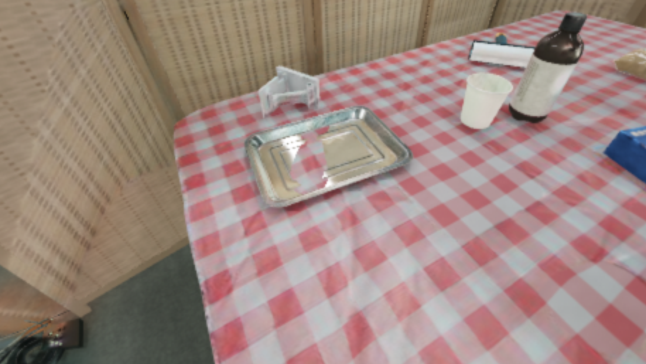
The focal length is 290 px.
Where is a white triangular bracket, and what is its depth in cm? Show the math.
Pixel: (293, 82)
Edge pixels: (259, 94), (319, 83)
Apparent size = √((319 - 259)² + (94 - 83)²) = 61 px
Real size ≈ 12.0 cm
Distance = focal length × real size / apparent size = 290 × 12.0 / 61 = 57.0 cm
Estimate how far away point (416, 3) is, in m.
1.071
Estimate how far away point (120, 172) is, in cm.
86.3
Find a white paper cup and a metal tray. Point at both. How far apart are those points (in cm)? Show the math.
White paper cup: pixel (481, 109), depth ≈ 52.1 cm
Metal tray: pixel (269, 152), depth ≈ 51.4 cm
Difference in the image plane ≈ 38.5 cm
Depth difference = 52.1 - 51.4 = 0.7 cm
Straight-line distance = √(difference in the image plane² + depth difference²) = √(38.5² + 0.7²) = 38.5 cm
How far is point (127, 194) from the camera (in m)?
0.908
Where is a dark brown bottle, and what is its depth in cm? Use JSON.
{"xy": [551, 58], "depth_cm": 47.4}
